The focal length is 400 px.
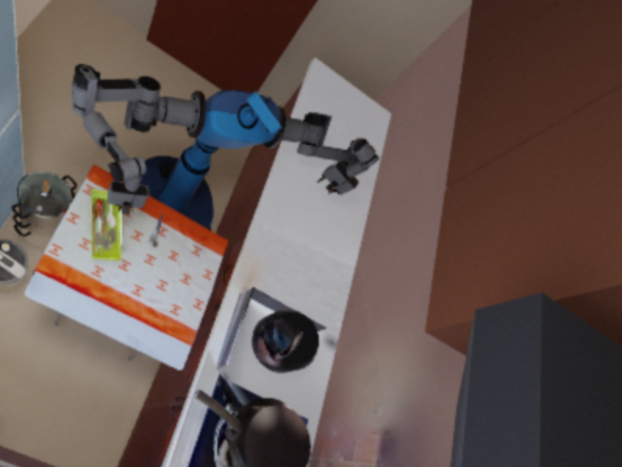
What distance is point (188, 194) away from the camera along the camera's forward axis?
217.0 cm

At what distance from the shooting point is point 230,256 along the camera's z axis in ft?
6.57

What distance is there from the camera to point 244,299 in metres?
1.61

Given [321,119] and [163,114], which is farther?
[321,119]

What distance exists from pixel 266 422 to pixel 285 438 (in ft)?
0.28

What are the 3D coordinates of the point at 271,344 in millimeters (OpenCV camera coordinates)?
(-145, 420, 1473)

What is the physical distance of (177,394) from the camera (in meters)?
1.53

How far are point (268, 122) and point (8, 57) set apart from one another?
36.67 inches

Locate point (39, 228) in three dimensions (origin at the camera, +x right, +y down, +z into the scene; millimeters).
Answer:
(-1361, -49, 1787)

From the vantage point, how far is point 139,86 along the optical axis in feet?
4.58

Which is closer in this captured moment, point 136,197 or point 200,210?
point 136,197

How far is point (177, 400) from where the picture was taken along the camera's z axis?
1.47 meters

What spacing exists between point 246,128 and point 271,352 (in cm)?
87.8

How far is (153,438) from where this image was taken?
147.8 cm

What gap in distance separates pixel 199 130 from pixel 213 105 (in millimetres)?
101

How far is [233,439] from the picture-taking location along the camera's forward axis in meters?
1.20

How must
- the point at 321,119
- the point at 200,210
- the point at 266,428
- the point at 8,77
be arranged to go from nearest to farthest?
the point at 266,428, the point at 8,77, the point at 321,119, the point at 200,210
